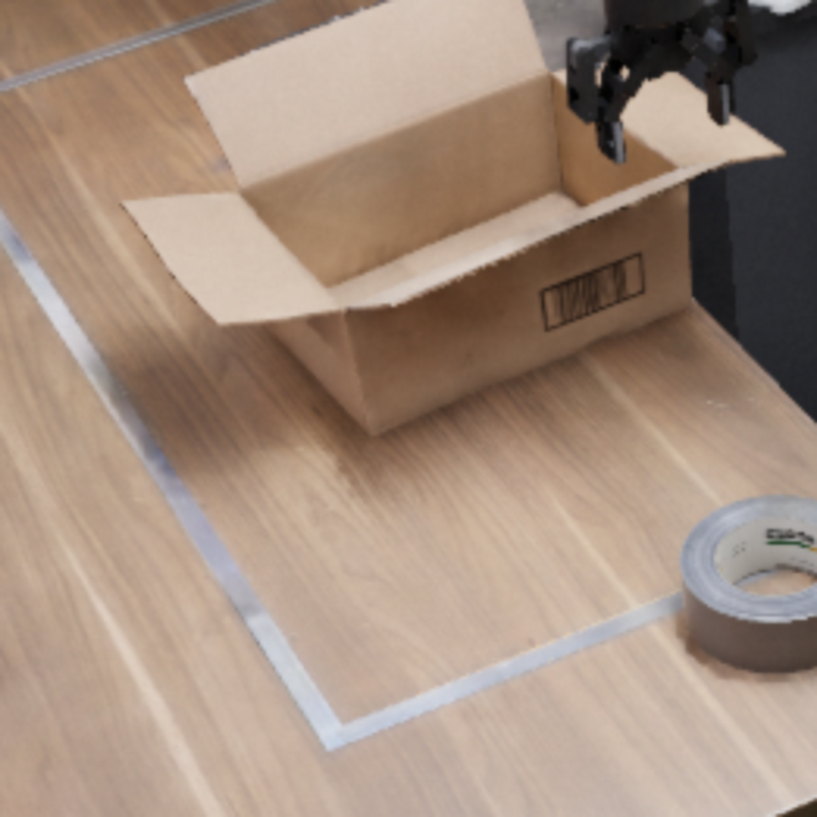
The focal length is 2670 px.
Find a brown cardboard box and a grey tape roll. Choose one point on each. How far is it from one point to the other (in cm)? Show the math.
Brown cardboard box: pixel (408, 270), depth ≈ 232.3 cm
Grey tape roll: pixel (740, 524), depth ≈ 193.4 cm
Offset across the image ≈ 31.6 cm
Depth offset = 232.3 − 193.4 = 38.9 cm
Total distance = √(offset across the image² + depth offset²) = √(31.6² + 38.9²) = 50.1 cm
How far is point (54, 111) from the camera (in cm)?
263.2
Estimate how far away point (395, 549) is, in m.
2.036
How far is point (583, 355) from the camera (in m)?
2.208
